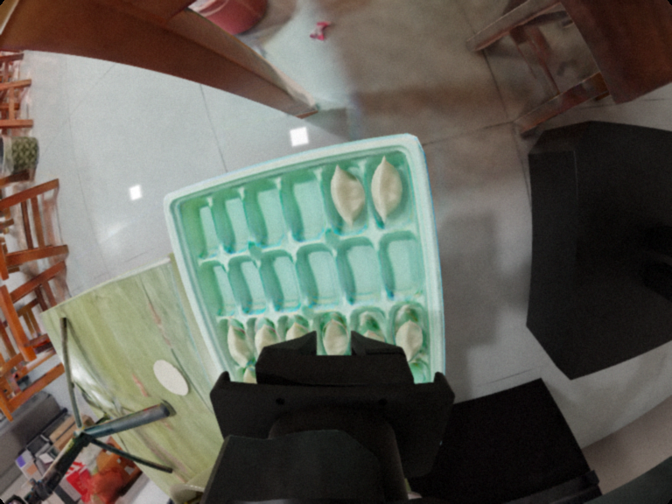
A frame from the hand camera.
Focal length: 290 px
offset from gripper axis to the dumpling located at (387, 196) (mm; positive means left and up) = (-40, 103)
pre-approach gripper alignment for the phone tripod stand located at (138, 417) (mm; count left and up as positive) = (336, -246)
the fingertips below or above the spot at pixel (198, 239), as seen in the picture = below
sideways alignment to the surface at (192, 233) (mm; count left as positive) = 142
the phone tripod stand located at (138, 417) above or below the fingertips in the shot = below
